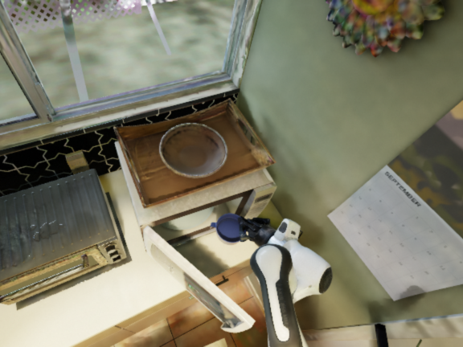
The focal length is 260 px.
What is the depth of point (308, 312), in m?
1.315
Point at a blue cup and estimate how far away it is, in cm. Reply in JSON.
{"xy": [225, 228], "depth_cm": 94.6}
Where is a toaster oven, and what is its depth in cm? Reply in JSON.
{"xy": [67, 230], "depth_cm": 87.6}
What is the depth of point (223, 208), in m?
1.187
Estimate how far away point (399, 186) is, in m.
0.671
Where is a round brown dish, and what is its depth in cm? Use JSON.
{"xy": [187, 153], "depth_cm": 101.2}
